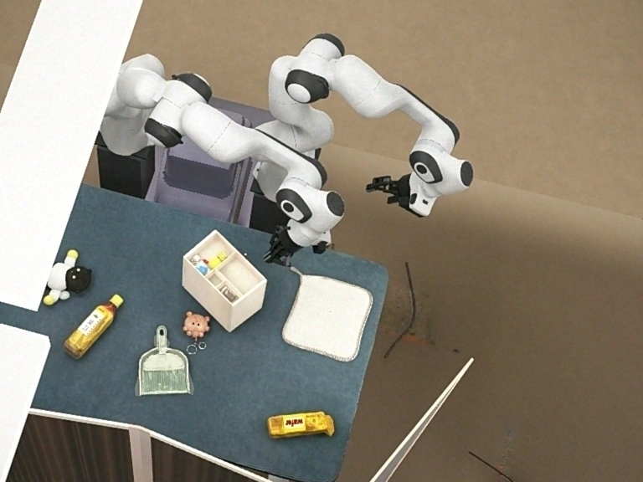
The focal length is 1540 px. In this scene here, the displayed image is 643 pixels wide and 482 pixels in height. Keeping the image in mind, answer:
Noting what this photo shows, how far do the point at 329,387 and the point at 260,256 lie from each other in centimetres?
45.1

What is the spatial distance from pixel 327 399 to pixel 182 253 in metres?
0.619

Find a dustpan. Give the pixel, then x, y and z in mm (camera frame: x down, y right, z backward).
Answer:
(164, 364), at (357, -454, -4467)

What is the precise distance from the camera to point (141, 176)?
15.858ft

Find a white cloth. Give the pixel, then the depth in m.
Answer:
[342,334], 4.566 m

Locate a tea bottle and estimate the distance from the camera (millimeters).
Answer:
[105, 317], 4459 millimeters

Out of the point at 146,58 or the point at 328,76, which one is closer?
the point at 328,76

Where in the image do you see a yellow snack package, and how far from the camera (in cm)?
(289, 425), 441.1 cm

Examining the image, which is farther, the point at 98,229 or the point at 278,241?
the point at 98,229

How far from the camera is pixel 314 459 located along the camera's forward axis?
14.535 ft

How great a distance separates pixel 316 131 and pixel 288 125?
0.265ft

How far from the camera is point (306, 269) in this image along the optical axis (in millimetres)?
4631

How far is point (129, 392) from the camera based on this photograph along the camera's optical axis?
14.590 feet

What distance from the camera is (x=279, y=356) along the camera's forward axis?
14.858ft

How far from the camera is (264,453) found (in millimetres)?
4423

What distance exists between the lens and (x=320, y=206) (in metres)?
4.082

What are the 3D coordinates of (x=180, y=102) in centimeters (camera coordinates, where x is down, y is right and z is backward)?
(-36.9, -37.6, -411.0)

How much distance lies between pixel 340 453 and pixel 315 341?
34.1 centimetres

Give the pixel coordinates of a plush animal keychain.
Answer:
[201,324]

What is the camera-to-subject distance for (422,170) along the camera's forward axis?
4.177 metres

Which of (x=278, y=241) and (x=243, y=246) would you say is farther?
(x=243, y=246)

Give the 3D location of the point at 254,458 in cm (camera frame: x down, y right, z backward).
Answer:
(62.4, -19.0, -441.4)
